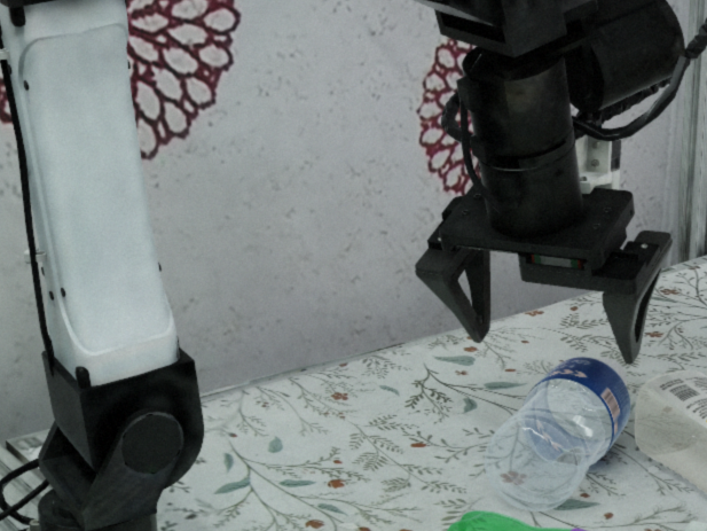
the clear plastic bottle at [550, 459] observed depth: 94.8 centimetres
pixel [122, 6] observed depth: 73.3 centimetres
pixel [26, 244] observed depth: 112.3 centimetres
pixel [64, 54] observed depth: 72.8 centimetres
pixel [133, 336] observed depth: 78.2 centimetres
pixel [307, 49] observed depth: 121.9 centimetres
